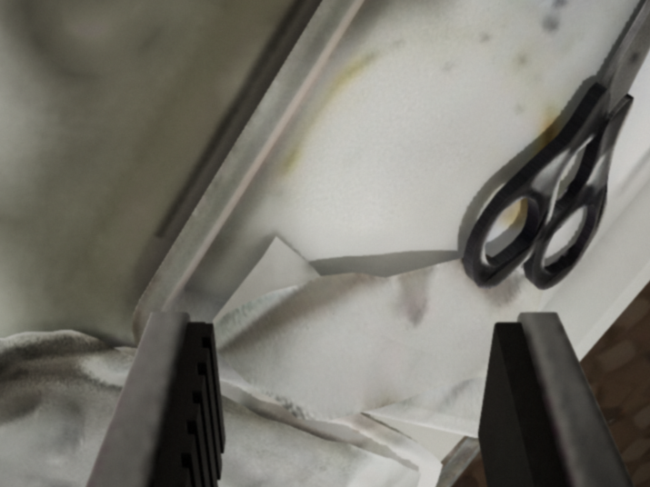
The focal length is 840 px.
Compute the depth of the black handled scissors at x=589, y=124 in camera coordinates.
Answer: I'd say 29.0 cm.
The spot at x=378, y=155 is how far from the black handled scissors at x=589, y=124?
Answer: Roughly 7.5 cm.
Distance between the spot at x=313, y=310 and the spot at x=341, y=277 please
Answer: Roughly 1.5 cm in a straight line.
